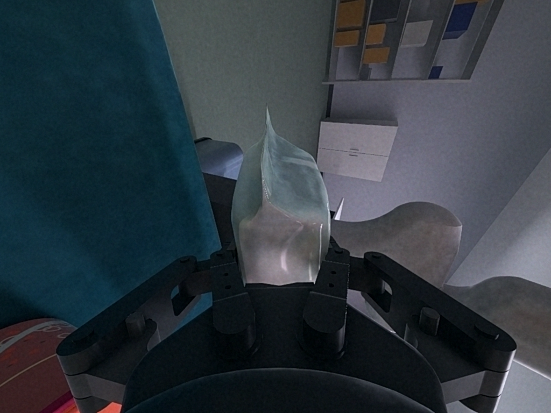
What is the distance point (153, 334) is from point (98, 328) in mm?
17

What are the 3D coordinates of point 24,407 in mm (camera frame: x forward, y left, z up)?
(105, 137, -110)

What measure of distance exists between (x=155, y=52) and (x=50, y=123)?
124 mm

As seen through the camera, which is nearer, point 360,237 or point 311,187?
point 311,187

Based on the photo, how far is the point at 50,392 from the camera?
0.368 feet

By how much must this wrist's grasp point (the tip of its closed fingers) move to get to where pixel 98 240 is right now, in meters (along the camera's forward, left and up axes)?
(0.049, 0.189, -0.007)

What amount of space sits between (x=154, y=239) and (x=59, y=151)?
13.3 cm

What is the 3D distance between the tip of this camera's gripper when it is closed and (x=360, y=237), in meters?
0.247

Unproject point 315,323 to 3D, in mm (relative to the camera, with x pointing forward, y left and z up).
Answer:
(54, -11, -33)

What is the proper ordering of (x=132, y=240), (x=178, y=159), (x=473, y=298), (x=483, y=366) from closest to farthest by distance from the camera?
(x=483, y=366) < (x=132, y=240) < (x=178, y=159) < (x=473, y=298)

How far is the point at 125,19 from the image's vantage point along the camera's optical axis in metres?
0.179

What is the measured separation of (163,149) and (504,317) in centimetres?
48.2

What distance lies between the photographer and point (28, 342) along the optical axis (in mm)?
144

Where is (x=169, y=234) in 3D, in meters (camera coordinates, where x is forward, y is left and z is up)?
(0.279, 0.153, -0.041)

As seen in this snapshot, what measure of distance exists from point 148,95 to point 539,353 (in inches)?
21.26

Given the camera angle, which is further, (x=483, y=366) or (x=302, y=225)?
(x=302, y=225)

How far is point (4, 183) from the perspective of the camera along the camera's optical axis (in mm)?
141

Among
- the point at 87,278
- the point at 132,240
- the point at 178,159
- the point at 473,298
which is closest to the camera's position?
the point at 87,278

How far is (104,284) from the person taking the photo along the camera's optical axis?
0.217 metres

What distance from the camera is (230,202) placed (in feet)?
1.403

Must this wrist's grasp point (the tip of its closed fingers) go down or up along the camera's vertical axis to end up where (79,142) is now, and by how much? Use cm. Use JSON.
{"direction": "up", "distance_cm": 8.5}

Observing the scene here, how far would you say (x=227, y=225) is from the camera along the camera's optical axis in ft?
1.438

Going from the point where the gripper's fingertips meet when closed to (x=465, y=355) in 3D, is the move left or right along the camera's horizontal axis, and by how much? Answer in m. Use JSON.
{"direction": "right", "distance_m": 0.054}

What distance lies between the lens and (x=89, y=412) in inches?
2.38

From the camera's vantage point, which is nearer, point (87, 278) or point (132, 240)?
point (87, 278)

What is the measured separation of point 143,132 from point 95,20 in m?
0.091

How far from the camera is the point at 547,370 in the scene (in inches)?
8.98
